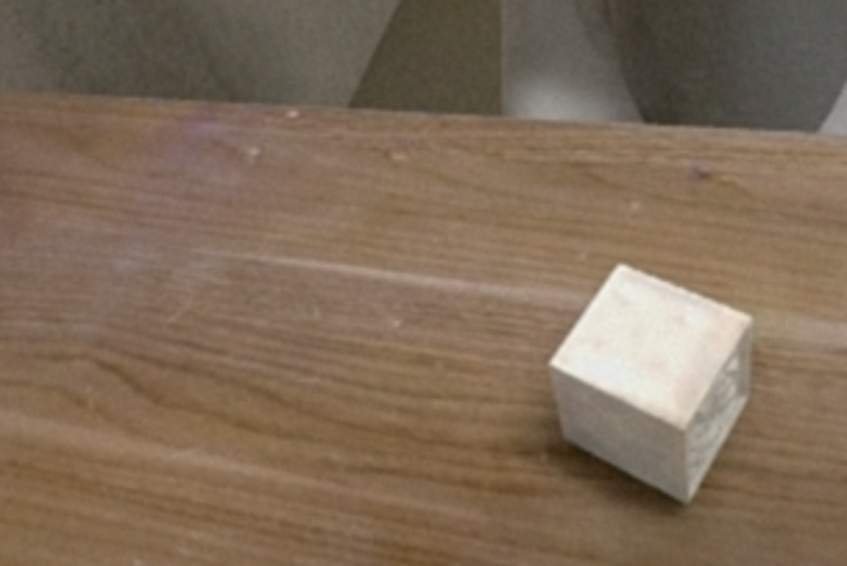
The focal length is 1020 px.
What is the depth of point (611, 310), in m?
0.37
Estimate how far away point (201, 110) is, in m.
0.60
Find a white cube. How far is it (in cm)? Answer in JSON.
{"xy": [647, 341], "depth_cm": 36.1}
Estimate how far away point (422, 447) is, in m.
0.41
